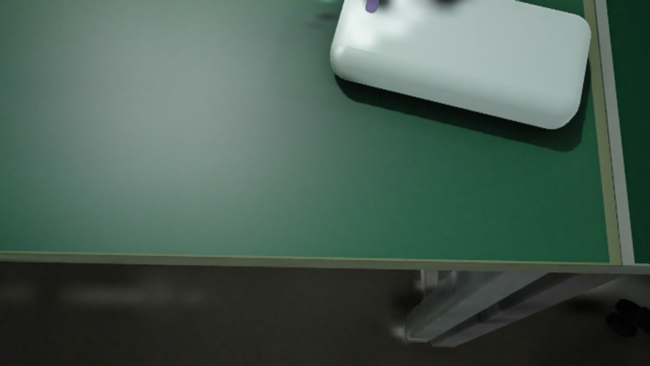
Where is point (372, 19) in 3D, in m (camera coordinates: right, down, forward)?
(0.029, -0.098, 0.424)

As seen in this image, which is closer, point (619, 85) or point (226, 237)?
point (226, 237)

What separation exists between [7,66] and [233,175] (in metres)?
0.163

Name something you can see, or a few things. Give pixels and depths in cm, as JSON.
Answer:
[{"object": "white rounded block", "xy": [538, 45], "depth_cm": 42.0}]

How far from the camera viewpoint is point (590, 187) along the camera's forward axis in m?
0.427

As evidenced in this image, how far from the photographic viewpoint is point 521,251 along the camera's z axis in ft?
1.361

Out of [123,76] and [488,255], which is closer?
[488,255]

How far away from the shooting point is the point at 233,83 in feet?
1.462

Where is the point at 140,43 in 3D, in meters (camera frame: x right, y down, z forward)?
(-0.119, -0.090, 0.454)

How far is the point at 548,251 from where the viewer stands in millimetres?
415

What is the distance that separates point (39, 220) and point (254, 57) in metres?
0.165

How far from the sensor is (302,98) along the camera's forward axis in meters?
0.443

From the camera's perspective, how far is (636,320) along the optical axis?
106.7cm

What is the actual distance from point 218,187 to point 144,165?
0.048 metres

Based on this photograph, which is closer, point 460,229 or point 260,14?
point 460,229

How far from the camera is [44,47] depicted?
17.79 inches

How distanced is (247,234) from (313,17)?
0.493 ft

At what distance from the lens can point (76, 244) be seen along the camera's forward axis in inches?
16.28
